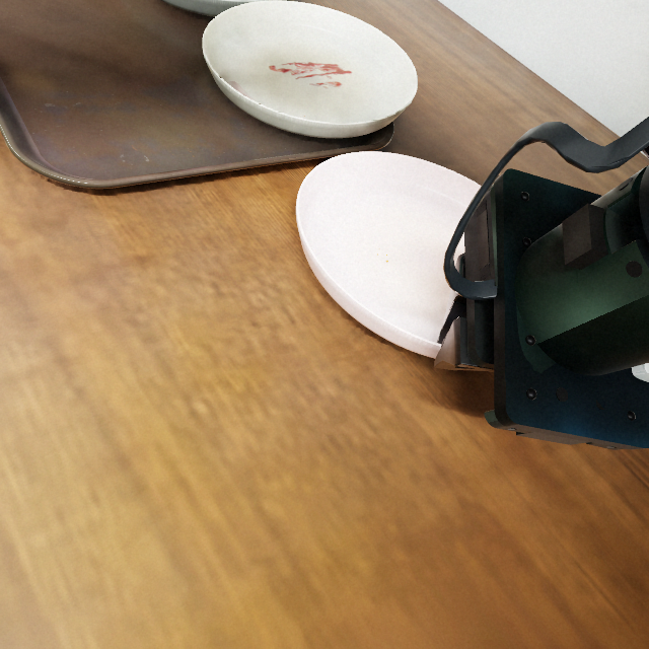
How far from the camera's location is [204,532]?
0.225 m

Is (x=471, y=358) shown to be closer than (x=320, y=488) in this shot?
Yes

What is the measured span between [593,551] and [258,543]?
0.576 ft

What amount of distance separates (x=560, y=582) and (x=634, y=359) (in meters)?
0.144

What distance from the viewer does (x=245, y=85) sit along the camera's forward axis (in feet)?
1.450

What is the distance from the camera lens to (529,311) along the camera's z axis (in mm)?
188

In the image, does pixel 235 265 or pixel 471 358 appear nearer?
pixel 471 358

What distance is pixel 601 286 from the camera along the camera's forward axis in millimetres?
158

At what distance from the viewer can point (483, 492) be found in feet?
0.909

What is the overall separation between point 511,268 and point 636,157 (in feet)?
1.750

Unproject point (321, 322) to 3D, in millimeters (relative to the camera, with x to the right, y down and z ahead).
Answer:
(-2, -1, 316)

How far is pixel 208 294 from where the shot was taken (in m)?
0.304

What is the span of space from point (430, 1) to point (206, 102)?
0.485 metres

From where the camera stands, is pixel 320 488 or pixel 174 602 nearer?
pixel 174 602

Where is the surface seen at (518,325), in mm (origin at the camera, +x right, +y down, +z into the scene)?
(70, 0, 191)

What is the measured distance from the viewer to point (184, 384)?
10.40 inches

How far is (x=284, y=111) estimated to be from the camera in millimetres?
432
